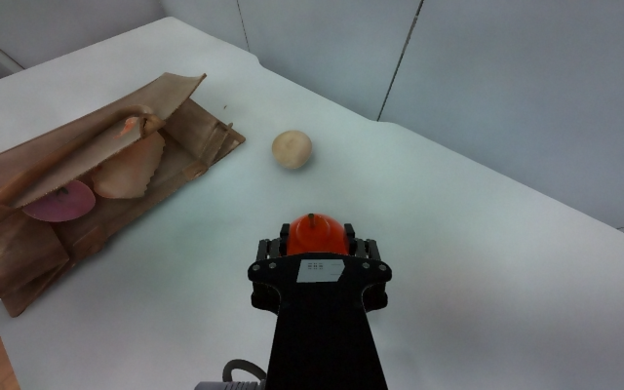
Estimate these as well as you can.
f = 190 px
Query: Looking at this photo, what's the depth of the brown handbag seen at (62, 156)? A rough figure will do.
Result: 10 inches.
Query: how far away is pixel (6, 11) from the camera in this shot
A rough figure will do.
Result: 17 inches.
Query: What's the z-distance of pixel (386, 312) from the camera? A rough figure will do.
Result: 9 inches.
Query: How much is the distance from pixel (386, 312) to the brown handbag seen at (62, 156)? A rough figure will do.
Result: 19 inches.
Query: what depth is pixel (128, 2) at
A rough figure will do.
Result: 22 inches.
